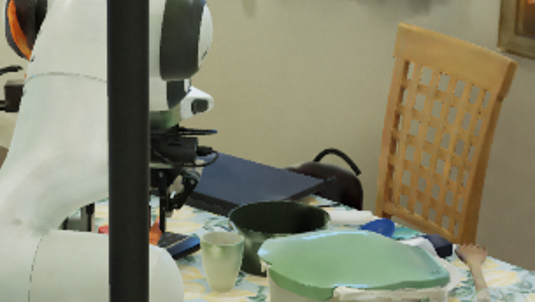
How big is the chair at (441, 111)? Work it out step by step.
Actual span ≈ 47.2 cm
Opposite edges: (414, 226), (459, 40)
Apparent span = sqrt((459 - 414)^2 + (226 - 40)^2) = 191 px
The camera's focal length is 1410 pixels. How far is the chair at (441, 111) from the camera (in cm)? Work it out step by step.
Distance = focal length * actual span / apparent span = 1410 * 47.2 / 191 = 348.4 cm
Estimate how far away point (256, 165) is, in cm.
296.4
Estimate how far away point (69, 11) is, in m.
1.354
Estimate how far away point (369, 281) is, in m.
1.909
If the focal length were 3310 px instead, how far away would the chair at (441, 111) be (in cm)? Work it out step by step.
Distance = focal length * actual span / apparent span = 3310 * 47.2 / 191 = 818.0 cm
